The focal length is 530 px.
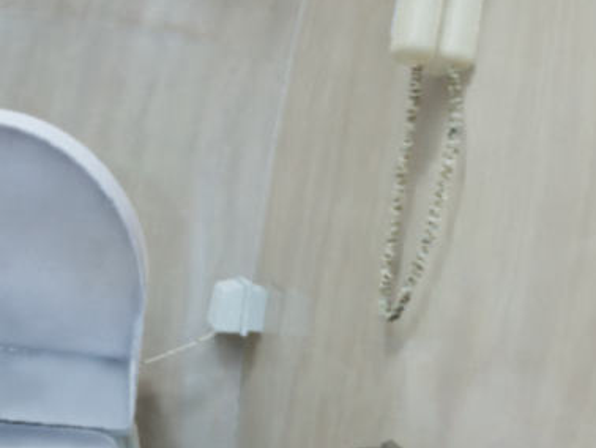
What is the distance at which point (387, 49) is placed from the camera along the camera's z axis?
29.31 inches

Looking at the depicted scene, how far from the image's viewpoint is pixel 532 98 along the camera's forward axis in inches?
17.35

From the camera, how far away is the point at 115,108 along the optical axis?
1116 millimetres

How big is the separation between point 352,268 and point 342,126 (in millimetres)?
247

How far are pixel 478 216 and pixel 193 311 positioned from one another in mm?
845

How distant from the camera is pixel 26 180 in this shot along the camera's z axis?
570 millimetres

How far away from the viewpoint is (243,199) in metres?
1.222

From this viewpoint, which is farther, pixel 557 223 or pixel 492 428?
pixel 492 428

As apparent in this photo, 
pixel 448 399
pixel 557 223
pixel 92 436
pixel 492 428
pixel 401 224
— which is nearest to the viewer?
pixel 557 223

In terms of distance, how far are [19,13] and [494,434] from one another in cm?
119.8

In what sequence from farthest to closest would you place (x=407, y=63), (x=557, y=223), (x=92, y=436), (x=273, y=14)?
1. (x=273, y=14)
2. (x=92, y=436)
3. (x=407, y=63)
4. (x=557, y=223)

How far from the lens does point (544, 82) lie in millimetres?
427

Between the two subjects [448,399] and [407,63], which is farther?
[407,63]

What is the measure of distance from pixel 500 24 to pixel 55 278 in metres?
0.623

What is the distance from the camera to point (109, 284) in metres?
0.697

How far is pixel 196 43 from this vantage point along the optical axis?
1.161 metres

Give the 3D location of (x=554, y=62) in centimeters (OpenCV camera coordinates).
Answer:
(21.8, -14.9, 41.9)

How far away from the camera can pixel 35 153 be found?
0.551 m

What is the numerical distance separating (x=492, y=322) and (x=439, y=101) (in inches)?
10.70

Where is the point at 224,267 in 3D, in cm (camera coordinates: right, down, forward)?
(-16.9, 9.7, 121.8)

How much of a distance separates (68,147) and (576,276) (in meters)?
0.491

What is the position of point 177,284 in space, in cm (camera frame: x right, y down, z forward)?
(-27.4, 13.1, 118.5)

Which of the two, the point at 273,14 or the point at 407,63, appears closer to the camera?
the point at 407,63
